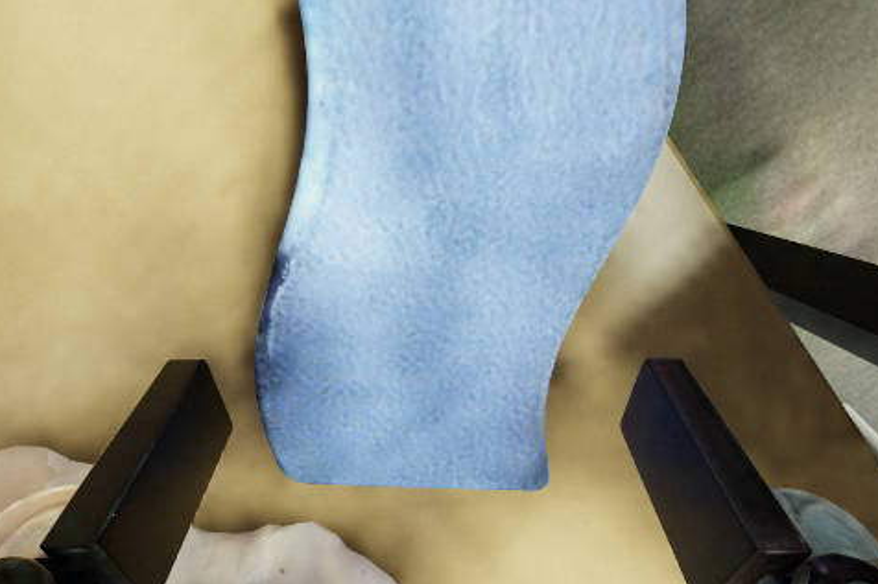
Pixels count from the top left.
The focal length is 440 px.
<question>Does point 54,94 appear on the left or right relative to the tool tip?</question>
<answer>Left.</answer>
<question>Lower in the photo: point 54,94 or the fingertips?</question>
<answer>The fingertips.</answer>
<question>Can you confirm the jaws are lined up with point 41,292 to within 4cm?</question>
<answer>No.</answer>
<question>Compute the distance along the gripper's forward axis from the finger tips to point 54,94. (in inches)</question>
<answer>0.9in.</answer>
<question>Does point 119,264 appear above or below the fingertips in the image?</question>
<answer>Above.</answer>
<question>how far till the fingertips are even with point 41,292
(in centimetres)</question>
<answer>1.0cm.</answer>
